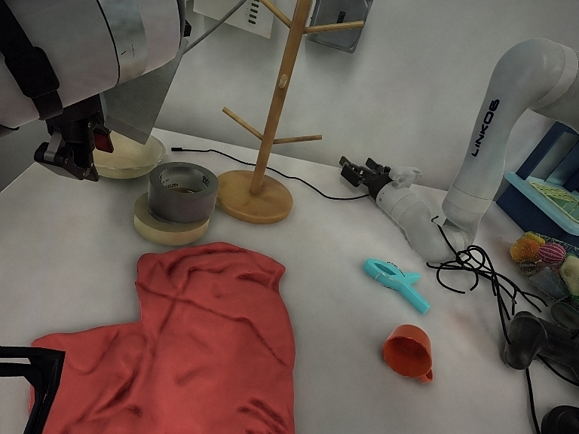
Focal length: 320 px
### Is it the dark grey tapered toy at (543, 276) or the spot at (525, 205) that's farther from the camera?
the spot at (525, 205)

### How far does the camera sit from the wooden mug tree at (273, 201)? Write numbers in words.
six hundred seventeen millimetres

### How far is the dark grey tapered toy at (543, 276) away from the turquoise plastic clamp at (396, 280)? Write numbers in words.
three hundred forty-six millimetres

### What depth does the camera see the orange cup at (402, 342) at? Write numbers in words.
four hundred forty-two millimetres

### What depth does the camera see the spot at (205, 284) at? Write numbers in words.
three hundred ninety-six millimetres

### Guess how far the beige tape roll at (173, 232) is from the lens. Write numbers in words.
four hundred sixty-two millimetres

